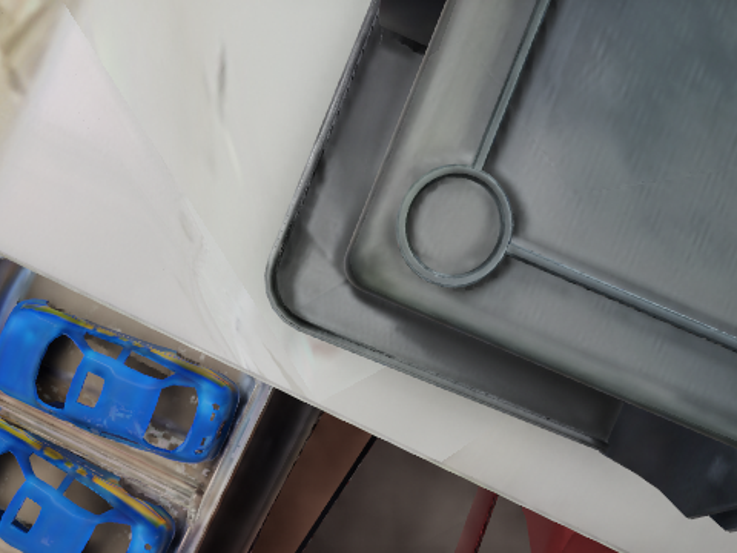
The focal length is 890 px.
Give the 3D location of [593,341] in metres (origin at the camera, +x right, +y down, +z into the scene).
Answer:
(0.037, 0.011, 0.144)

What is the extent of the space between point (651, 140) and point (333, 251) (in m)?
0.102

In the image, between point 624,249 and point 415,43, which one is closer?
point 624,249

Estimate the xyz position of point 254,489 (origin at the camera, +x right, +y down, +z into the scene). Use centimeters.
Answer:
(-6.2, 11.5, 48.4)

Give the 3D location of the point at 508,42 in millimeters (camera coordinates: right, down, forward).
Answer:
(23, -38, 143)

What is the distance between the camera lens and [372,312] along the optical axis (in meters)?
0.228

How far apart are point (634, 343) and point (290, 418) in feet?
1.163

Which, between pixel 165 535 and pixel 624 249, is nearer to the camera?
pixel 624 249

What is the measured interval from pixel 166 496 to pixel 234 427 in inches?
1.91

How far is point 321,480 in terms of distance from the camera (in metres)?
0.665

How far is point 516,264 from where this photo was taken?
144 mm

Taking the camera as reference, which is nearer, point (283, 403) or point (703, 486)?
point (703, 486)

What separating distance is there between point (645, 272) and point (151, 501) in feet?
1.293

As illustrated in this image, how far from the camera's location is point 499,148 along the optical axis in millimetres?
143

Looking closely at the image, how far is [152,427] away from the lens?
0.480m

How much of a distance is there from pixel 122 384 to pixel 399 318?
251mm

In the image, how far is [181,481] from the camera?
1.575 ft

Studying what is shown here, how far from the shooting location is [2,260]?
0.446 m

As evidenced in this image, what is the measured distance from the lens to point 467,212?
14.4cm

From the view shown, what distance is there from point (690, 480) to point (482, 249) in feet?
0.211

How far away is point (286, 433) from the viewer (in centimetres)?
48.2

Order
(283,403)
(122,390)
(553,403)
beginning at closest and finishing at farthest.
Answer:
(553,403) → (122,390) → (283,403)

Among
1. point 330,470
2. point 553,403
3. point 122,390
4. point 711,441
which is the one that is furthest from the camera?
point 330,470
